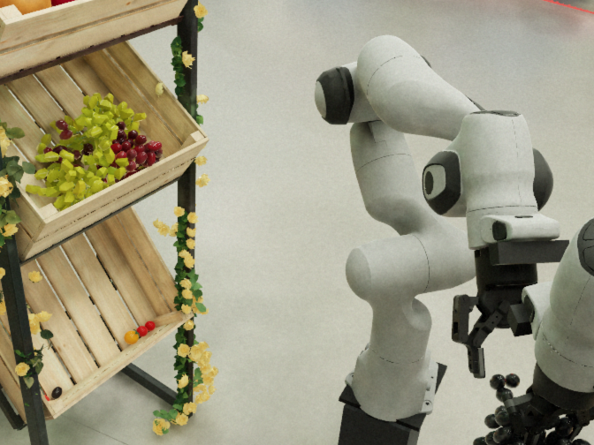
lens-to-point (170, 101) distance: 161 centimeters
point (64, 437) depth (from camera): 201 centimeters
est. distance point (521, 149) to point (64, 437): 153 centimeters
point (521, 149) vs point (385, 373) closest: point (521, 149)
